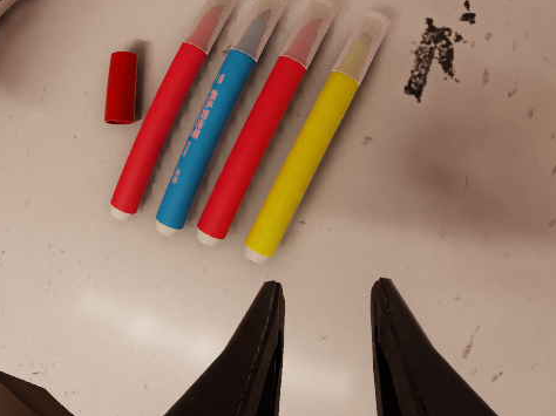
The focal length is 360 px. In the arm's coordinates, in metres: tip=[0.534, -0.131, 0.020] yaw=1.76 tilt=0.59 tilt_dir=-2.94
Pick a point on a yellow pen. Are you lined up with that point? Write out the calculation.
Yellow pen: pixel (300, 159)
Going straight down, the gripper lands at: (329, 245)
Offset right in the picture ≈ -0.012 m
Offset up in the picture ≈ 0.042 m
Picture right, in the arm's axes = (cos(yaw), sin(yaw)) = (cos(1.76), sin(1.76)) = (-0.188, 0.982)
Picture up, in the arm's axes = (-sin(yaw), cos(yaw)) = (-0.982, -0.188)
Move = offset right × picture right + offset up × picture up = -0.012 × (-0.188, 0.982) + 0.042 × (-0.982, -0.188) = (-0.039, -0.020) m
New position = tip + move = (0.534, -0.131) + (-0.039, -0.020) = (0.495, -0.151) m
Length of the move = √((-0.039)² + (-0.020)²) = 0.044 m
Lined up (within 0.02 m)? 0.044 ≥ 0.02, so no
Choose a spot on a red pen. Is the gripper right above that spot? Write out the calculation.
Red pen: pixel (131, 189)
Going straight down, the gripper lands at: (329, 245)
Offset right in the picture ≈ -0.099 m
Offset up in the picture ≈ 0.029 m
Picture right, in the arm's axes = (cos(yaw), sin(yaw)) = (cos(1.76), sin(1.76)) = (-0.188, 0.982)
Picture up, in the arm's axes = (-sin(yaw), cos(yaw)) = (-0.982, -0.188)
Move = offset right × picture right + offset up × picture up = -0.099 × (-0.188, 0.982) + 0.029 × (-0.982, -0.188) = (-0.010, -0.103) m
New position = tip + move = (0.534, -0.131) + (-0.010, -0.103) = (0.524, -0.234) m
Length of the move = √((-0.010)² + (-0.103)²) = 0.103 m
Lined up (within 0.02 m)? 0.103 ≥ 0.02, so no
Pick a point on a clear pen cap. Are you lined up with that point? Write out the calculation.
Clear pen cap: pixel (257, 19)
Going straight down, the gripper lands at: (329, 245)
Offset right in the picture ≈ -0.033 m
Offset up in the picture ≈ 0.111 m
Picture right, in the arm's axes = (cos(yaw), sin(yaw)) = (cos(1.76), sin(1.76)) = (-0.188, 0.982)
Picture up, in the arm's axes = (-sin(yaw), cos(yaw)) = (-0.982, -0.188)
Move = offset right × picture right + offset up × picture up = -0.033 × (-0.188, 0.982) + 0.111 × (-0.982, -0.188) = (-0.103, -0.053) m
New position = tip + move = (0.534, -0.131) + (-0.103, -0.053) = (0.431, -0.184) m
Length of the move = √((-0.103)² + (-0.053)²) = 0.116 m
Lined up (within 0.02 m)? 0.116 ≥ 0.02, so no
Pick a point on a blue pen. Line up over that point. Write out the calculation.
Blue pen: pixel (196, 147)
Going straight down, the gripper lands at: (329, 245)
Offset right in the picture ≈ -0.062 m
Offset up in the picture ≈ 0.050 m
Picture right, in the arm's axes = (cos(yaw), sin(yaw)) = (cos(1.76), sin(1.76)) = (-0.188, 0.982)
Picture up, in the arm's axes = (-sin(yaw), cos(yaw)) = (-0.982, -0.188)
Move = offset right × picture right + offset up × picture up = -0.062 × (-0.188, 0.982) + 0.050 × (-0.982, -0.188) = (-0.037, -0.070) m
New position = tip + move = (0.534, -0.131) + (-0.037, -0.070) = (0.497, -0.201) m
Length of the move = √((-0.037)² + (-0.070)²) = 0.079 m
Lined up before moving (within 0.02 m)? 0.079 ≥ 0.02, so no
